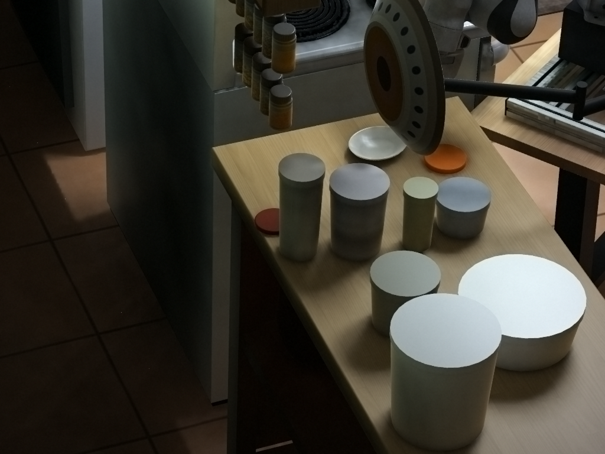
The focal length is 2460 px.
Please estimate the real-world length of the tub at (362, 219), taking its longest visible dimension. I need it in cm. Return JSON. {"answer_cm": 18}
What's the actual width across the tub at (362, 219) in cm? Return JSON. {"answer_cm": 10}
Measure the tub at (362, 219) to the small white dish at (377, 141), straight line. I need it in cm. Return JSON. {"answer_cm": 38}
Tell me the distance between the camera and the small white dish. I need it in cm. Return JSON. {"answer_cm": 475}
